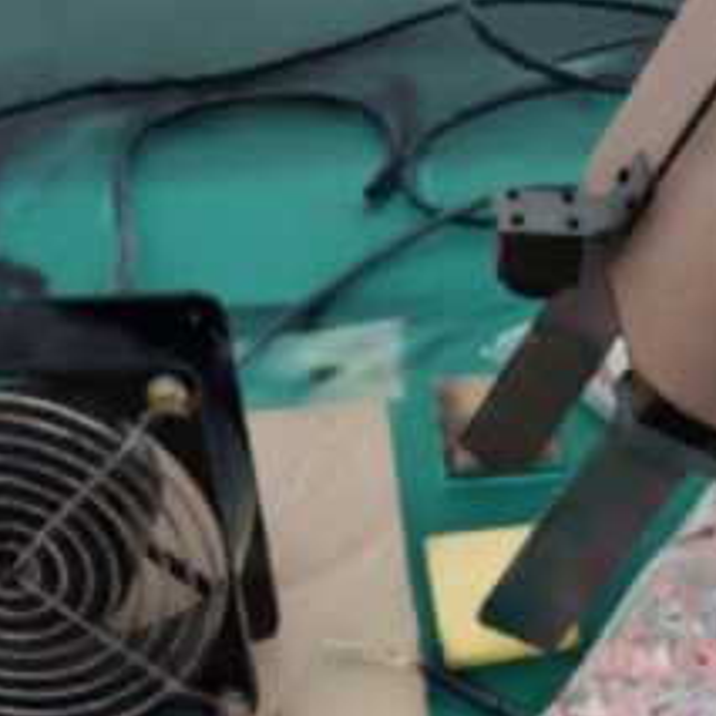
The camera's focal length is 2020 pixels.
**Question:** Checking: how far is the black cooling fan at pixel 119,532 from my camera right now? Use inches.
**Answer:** 21.7 inches

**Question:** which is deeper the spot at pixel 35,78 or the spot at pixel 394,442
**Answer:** The spot at pixel 35,78

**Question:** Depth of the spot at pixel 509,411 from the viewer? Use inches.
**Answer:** 25.9 inches

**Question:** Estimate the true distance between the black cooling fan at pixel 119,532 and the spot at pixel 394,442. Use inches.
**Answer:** 7.6 inches

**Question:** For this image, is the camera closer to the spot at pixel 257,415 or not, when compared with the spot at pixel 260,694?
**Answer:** No

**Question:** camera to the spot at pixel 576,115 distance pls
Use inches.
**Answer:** 38.3 inches

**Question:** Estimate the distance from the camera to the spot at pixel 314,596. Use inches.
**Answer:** 25.2 inches

